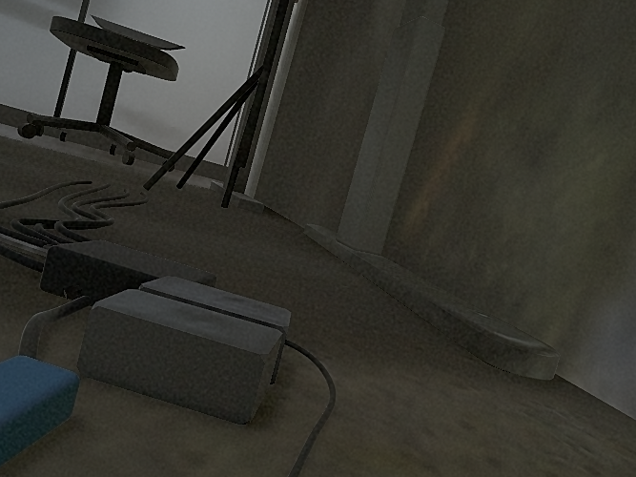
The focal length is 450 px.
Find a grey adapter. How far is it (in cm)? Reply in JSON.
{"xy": [133, 323], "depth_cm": 18.2}
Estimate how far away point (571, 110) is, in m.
0.45
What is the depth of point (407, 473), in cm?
18.0
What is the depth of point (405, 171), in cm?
71.5
